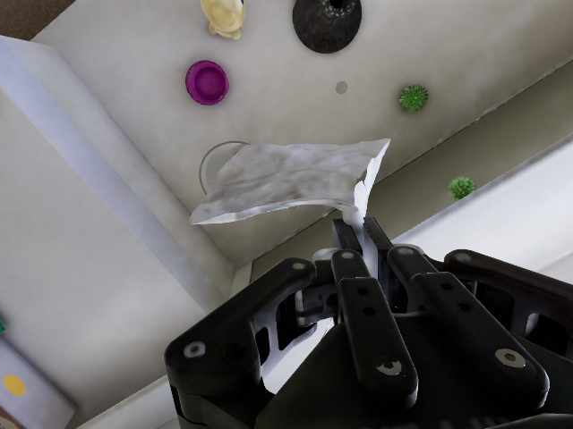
[request] Please tell me the depth of the purple cup at (213, 81) as seen from the camera. In inches, please. Just the number.
[reply] 20.0
[request] Depth estimate for the spot at (223, 13), please. In inches, please. Just the number.
[reply] 14.6
[request] Which is closer to the camera if you compare the white paper towel at (311, 177) and the spot at (381, 54)?
[reply] white paper towel at (311, 177)
[request] Is it the spot at (568, 101) or the spot at (134, 72) that's farther from the camera?
[reply] spot at (134, 72)
[request] Quick one: depth of the green spiky ball at (416, 103) in inches? Just the number.
[reply] 19.4
[request] The green spiky ball at (416, 103) to the white paper towel at (311, 177), how far in inches? Just the number.
[reply] 13.9
[request] What is the true 3D distance from the spot at (134, 72) to the purple cup at (213, 81) in inches? Just the number.
[reply] 4.5
[request] Which is closer: the spot at (457, 61), the spot at (184, 275)?
[reply] spot at (184, 275)
